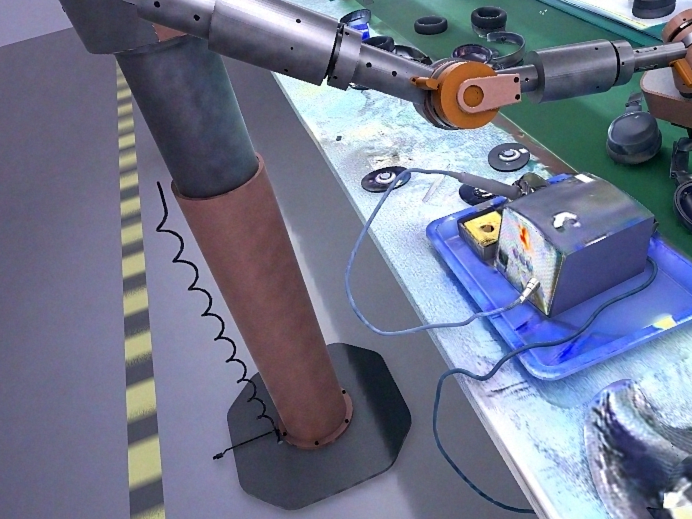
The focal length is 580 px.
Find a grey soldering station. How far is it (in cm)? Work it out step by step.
Position in the image: (548, 240)
Edge pixels: (502, 273), (641, 204)
Size in the image = sqrt((641 - 502)**2 + (273 - 204)**2) = 155 px
True size ~ 20.9 cm
Depth = focal length * true size / size in the image = 580 * 20.9 / 155 = 78.2 cm
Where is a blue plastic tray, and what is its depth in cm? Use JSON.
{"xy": [689, 300], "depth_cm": 77.7}
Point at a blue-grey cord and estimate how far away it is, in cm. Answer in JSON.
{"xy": [403, 173], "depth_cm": 80.3}
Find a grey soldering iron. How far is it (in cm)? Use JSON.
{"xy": [486, 185], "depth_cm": 84.2}
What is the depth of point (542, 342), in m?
0.731
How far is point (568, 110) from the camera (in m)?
1.208
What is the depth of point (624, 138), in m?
1.003
